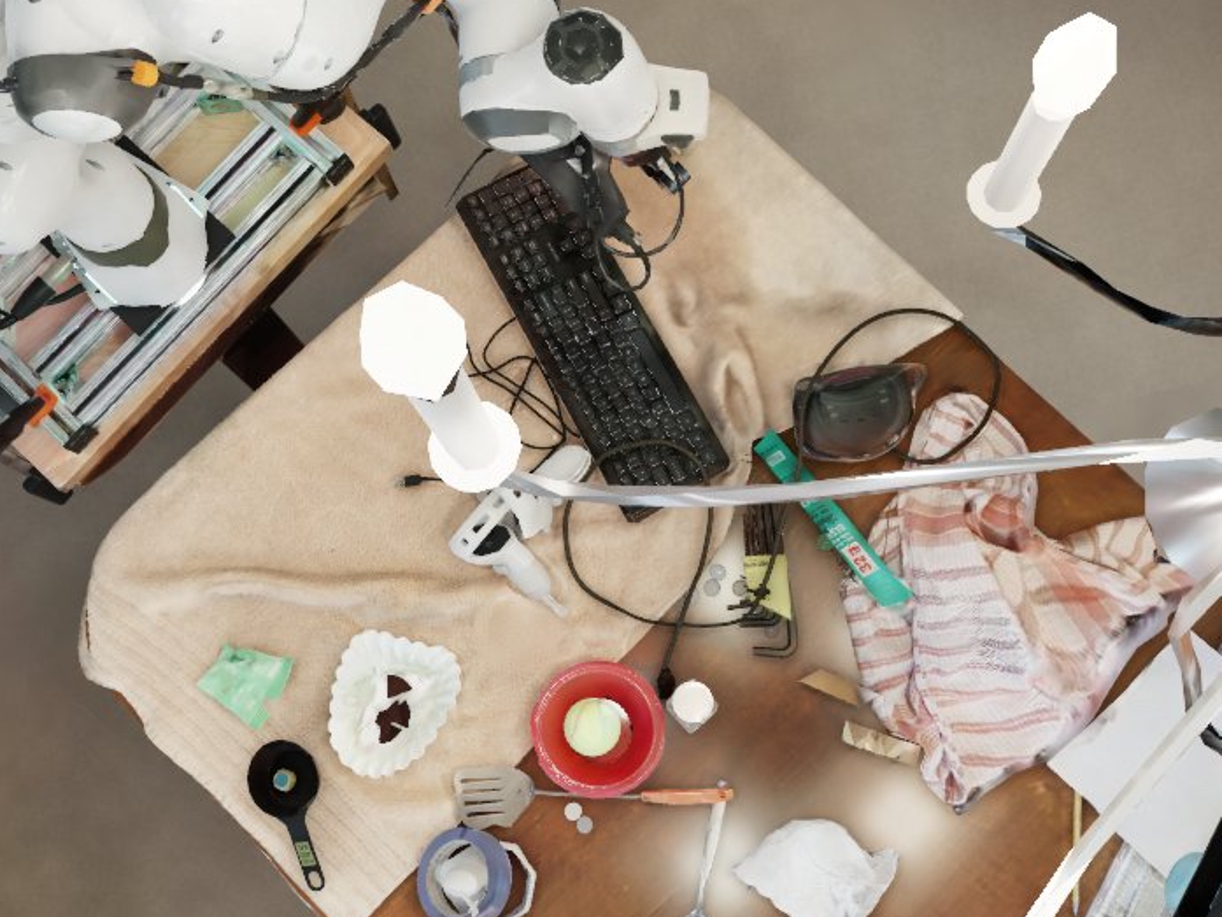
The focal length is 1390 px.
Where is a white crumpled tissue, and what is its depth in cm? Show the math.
Position in the image: (817, 851)
Edge pixels: (768, 834), (876, 903)
Size in pixels = sqrt((876 - 768)**2 + (903 - 834)**2) = 128 px
Physical size ~ 13.3 cm
Distance = focal length * physical size / size in pixels = 1390 * 13.3 / 128 = 144.4 cm
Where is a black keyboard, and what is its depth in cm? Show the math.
Position in the image: (612, 370)
Edge pixels: (478, 188), (627, 443)
Size in pixels = sqrt((627 - 478)**2 + (443 - 188)**2) = 295 px
Physical size ~ 36.9 cm
Distance = focal length * physical size / size in pixels = 1390 * 36.9 / 295 = 173.9 cm
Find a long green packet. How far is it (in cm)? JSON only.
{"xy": [831, 518], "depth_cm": 157.1}
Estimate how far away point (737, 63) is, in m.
2.551
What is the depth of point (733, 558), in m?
1.596
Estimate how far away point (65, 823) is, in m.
2.399
